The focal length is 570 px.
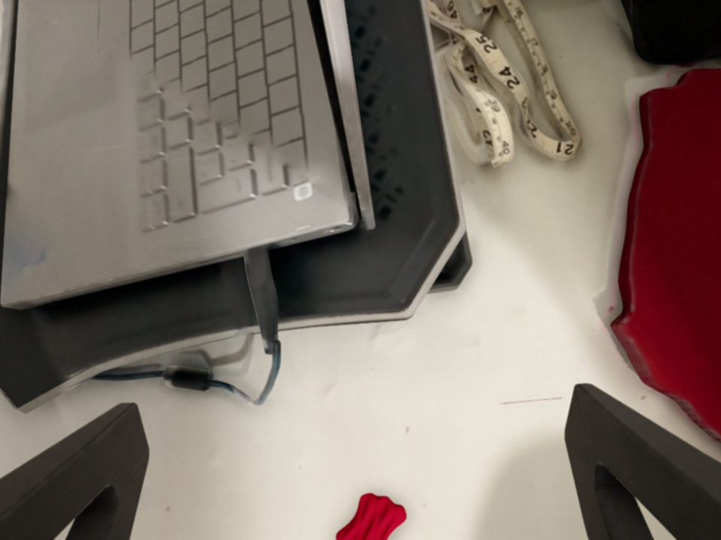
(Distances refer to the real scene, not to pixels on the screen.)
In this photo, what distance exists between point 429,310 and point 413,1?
0.173 meters

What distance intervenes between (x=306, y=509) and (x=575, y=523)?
5.84 inches

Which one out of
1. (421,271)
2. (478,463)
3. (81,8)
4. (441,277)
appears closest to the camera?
(421,271)

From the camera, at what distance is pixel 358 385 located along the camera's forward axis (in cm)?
34.2

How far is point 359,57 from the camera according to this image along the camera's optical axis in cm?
30.5

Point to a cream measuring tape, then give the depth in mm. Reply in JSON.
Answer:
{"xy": [495, 119], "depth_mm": 337}

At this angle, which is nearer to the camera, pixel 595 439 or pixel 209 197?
pixel 595 439

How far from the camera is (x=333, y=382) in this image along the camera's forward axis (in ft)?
1.131

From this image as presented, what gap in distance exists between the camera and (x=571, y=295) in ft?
1.110

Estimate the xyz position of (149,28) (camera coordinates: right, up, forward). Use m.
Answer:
(-0.125, 0.143, 0.346)

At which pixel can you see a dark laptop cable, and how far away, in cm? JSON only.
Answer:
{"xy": [173, 378], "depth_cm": 34.7}

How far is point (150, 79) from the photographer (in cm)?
33.5

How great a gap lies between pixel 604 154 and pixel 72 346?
342 mm

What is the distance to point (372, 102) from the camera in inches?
11.64

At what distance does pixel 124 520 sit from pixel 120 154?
27.0 cm

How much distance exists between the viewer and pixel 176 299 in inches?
12.38

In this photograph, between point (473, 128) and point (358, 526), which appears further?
point (473, 128)

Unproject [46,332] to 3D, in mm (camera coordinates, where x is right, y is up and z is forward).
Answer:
(-183, -37, 343)

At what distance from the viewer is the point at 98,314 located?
1.088 feet
